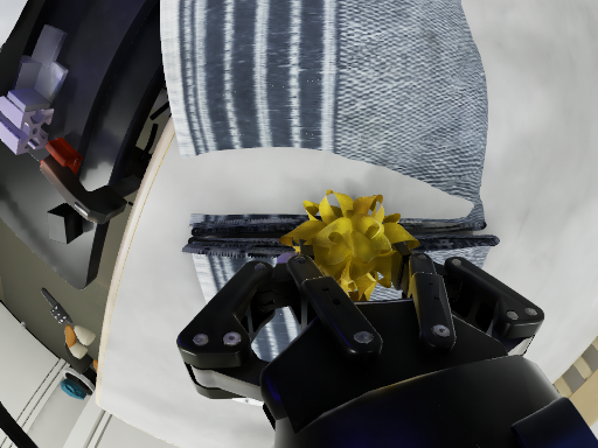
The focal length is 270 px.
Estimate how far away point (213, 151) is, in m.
0.17
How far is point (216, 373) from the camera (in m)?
0.07
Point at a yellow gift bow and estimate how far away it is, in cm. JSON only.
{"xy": [361, 237], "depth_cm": 13.7}
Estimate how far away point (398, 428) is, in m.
0.03
